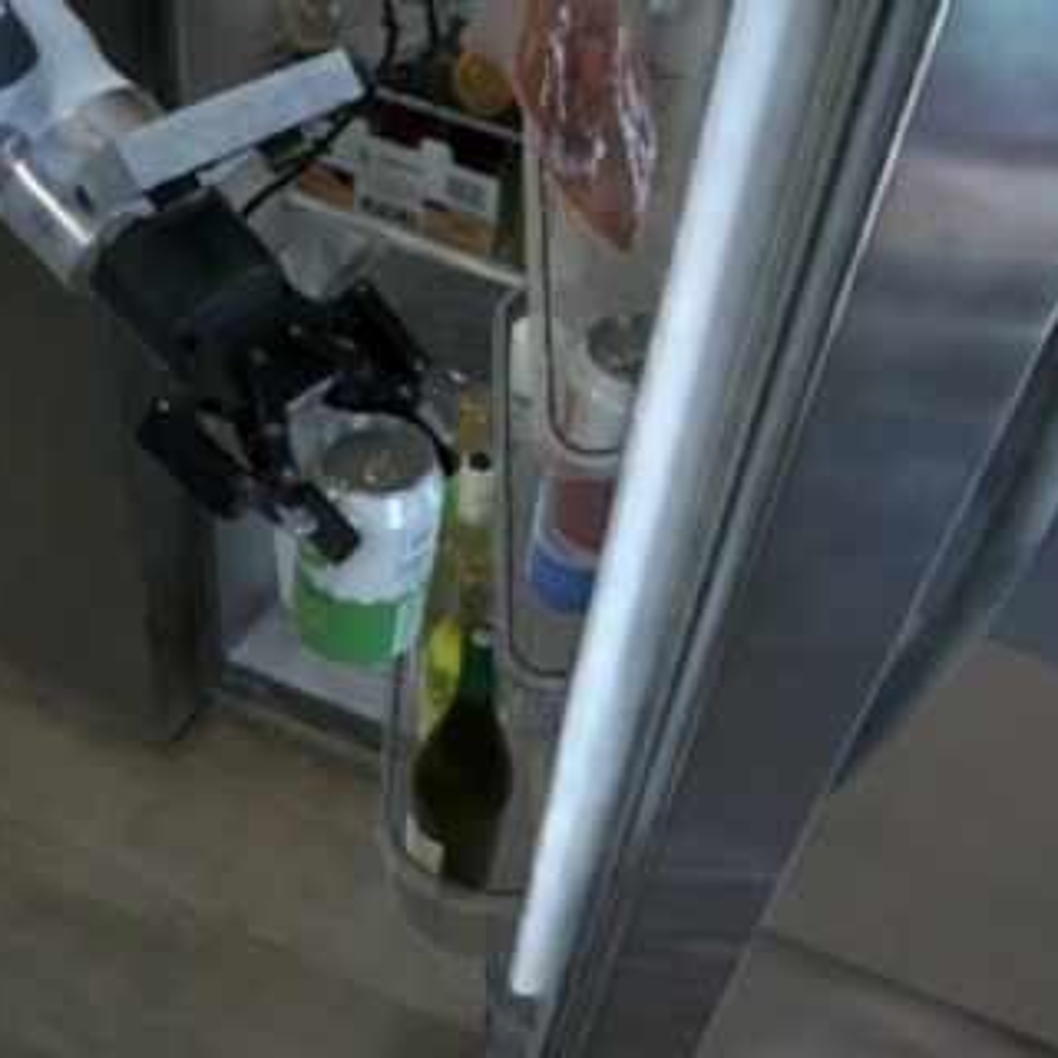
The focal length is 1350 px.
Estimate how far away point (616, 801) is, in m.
0.83
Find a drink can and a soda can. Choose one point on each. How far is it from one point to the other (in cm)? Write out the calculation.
Drink can: pixel (590, 388), depth ≈ 64.7 cm
Soda can: pixel (371, 603), depth ≈ 63.5 cm
Difference across the image ≈ 14.5 cm
Depth difference = 64.7 − 63.5 = 1.2 cm
Distance = √(difference across the image² + depth difference²) = √(14.5² + 1.2²) = 14.5 cm
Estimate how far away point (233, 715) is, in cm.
184.7
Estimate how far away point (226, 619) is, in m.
1.75
